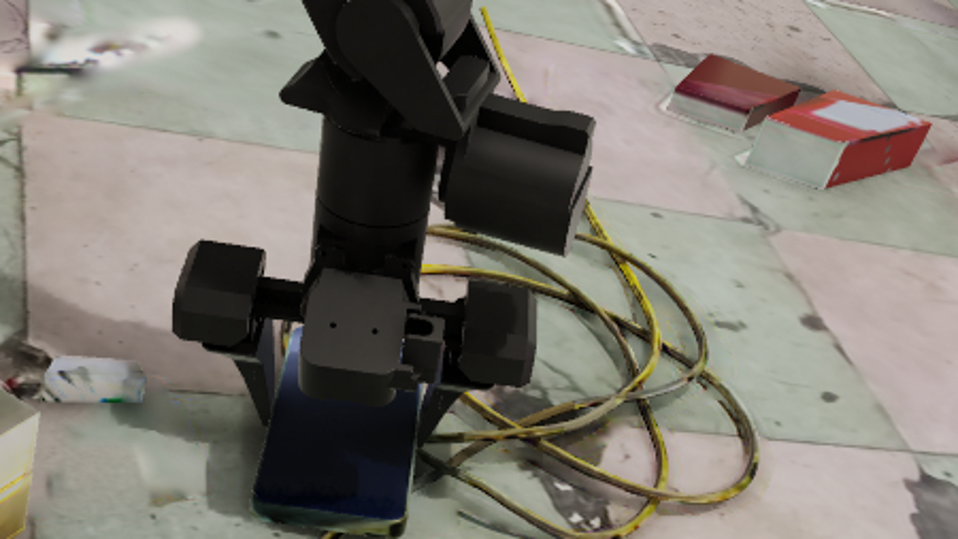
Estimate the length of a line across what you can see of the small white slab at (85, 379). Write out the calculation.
Physical span ≈ 5.4 cm
Edges: (42, 379), (146, 379)
Span in pixels = 146 - 42 = 104 px
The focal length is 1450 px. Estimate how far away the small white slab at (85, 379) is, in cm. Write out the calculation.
Depth = focal length * physical span / span in pixels = 1450 * 5.4 / 104 = 75.3 cm
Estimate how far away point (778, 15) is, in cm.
170.5
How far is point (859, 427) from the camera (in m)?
1.042
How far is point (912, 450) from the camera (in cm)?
104.1
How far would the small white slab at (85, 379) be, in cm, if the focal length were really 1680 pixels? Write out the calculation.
Depth = focal length * physical span / span in pixels = 1680 * 5.4 / 104 = 87.2 cm
